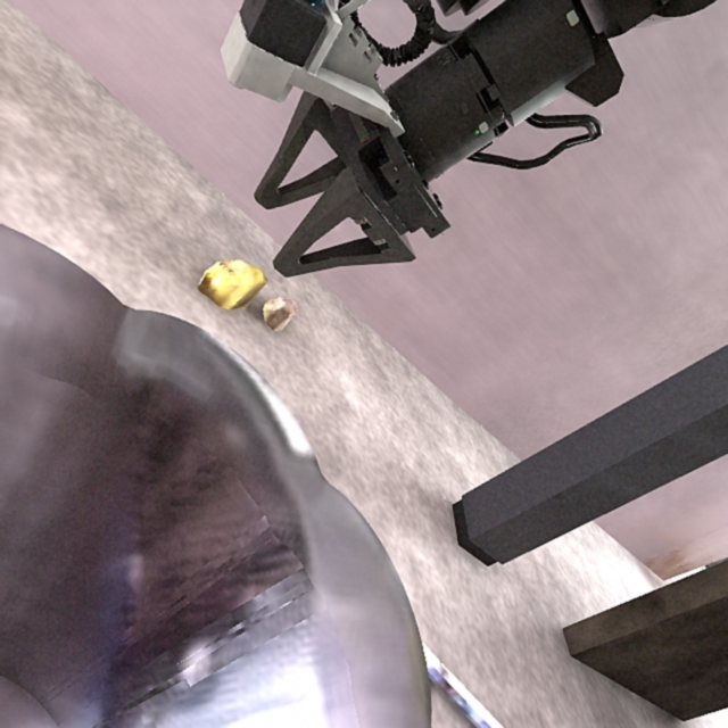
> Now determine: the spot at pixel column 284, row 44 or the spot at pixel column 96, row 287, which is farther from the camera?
The spot at pixel column 284, row 44
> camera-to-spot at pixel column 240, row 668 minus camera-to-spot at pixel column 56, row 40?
About -23.4 centimeters
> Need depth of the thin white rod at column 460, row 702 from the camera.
About 32.8 centimeters
